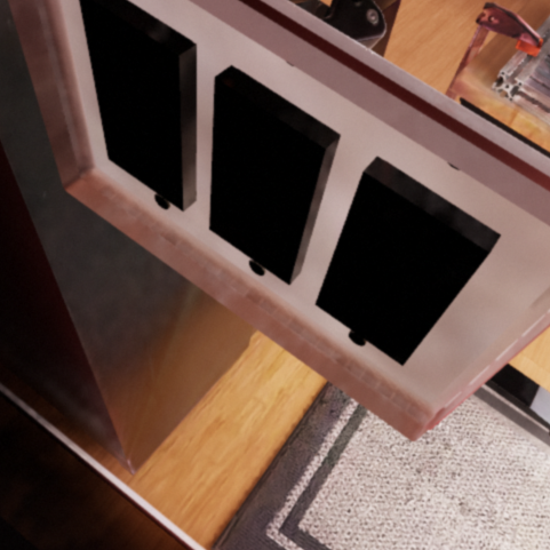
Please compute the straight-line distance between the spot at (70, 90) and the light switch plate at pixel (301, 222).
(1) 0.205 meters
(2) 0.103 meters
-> 2
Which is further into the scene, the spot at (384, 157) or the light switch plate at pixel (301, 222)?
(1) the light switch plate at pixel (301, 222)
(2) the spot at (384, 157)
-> 1
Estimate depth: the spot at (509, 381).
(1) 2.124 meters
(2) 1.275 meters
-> 2
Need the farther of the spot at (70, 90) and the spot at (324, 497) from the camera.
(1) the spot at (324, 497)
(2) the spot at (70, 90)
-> 1
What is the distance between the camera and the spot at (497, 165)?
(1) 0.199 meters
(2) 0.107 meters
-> 2
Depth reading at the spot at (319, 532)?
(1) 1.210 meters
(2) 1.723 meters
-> 1
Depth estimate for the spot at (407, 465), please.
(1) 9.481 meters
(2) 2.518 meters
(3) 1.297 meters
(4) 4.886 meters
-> 3
